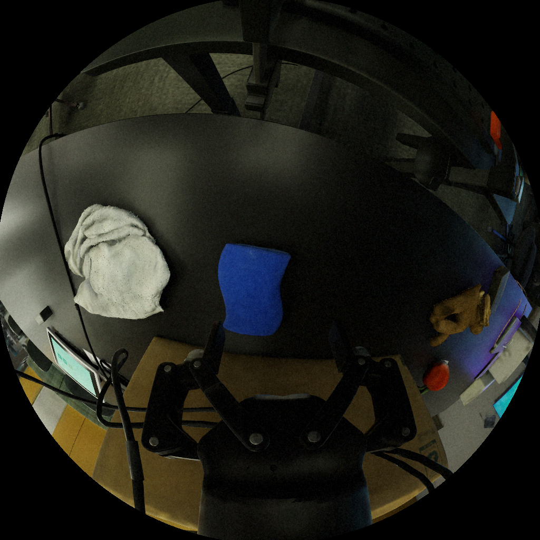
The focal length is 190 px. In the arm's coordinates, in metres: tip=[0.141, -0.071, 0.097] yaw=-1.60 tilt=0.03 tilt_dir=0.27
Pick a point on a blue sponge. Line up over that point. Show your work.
Blue sponge: pixel (260, 270)
Where the gripper would land: (276, 290)
Gap right in the picture ≈ -0.016 m
Gap up in the picture ≈ 0.024 m
Picture right, in the arm's axes = (cos(yaw), sin(yaw)) = (cos(-1.60), sin(-1.60)) = (-0.029, -1.000)
Picture up, in the arm's axes = (-sin(yaw), cos(yaw)) = (1.000, -0.029)
Move = gap right * picture right + gap up * picture up = -0.016 * (-0.029, -1.000) + 0.024 * (1.000, -0.029) = (0.024, 0.015) m
Goal = tip + move = (0.141, -0.071) + (0.024, 0.015) = (0.165, -0.056) m
Distance to move = sqrt(0.024^2 + 0.015^2) = 0.028 m
Lined up before the move (within 0.02 m)? 0.028 >= 0.02, so no
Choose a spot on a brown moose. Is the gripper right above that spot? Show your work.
Brown moose: pixel (459, 305)
Where the gripper would land: (276, 290)
Gap right in the picture ≈ 0.315 m
Gap up in the picture ≈ -0.039 m
Picture right, in the arm's axes = (cos(yaw), sin(yaw)) = (cos(-1.60), sin(-1.60)) = (-0.029, -1.000)
Picture up, in the arm's axes = (-sin(yaw), cos(yaw)) = (1.000, -0.029)
Move = gap right * picture right + gap up * picture up = 0.315 * (-0.029, -1.000) + (-0.039) * (1.000, -0.029) = (-0.048, -0.314) m
Goal = tip + move = (0.141, -0.071) + (-0.048, -0.314) = (0.093, -0.385) m
Distance to move = sqrt((-0.048)^2 + (-0.314)^2) = 0.318 m
Lined up (within 0.02 m)? 0.318 >= 0.02, so no
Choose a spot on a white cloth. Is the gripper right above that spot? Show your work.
White cloth: pixel (112, 282)
Where the gripper would land: (276, 290)
Gap right in the picture ≈ -0.197 m
Gap up in the picture ≈ 0.016 m
Picture right, in the arm's axes = (cos(yaw), sin(yaw)) = (cos(-1.60), sin(-1.60)) = (-0.029, -1.000)
Picture up, in the arm's axes = (-sin(yaw), cos(yaw)) = (1.000, -0.029)
Move = gap right * picture right + gap up * picture up = -0.197 * (-0.029, -1.000) + 0.016 * (1.000, -0.029) = (0.022, 0.197) m
Goal = tip + move = (0.141, -0.071) + (0.022, 0.197) = (0.163, 0.126) m
Distance to move = sqrt(0.022^2 + 0.197^2) = 0.198 m
Lined up (within 0.02 m)? 0.198 >= 0.02, so no
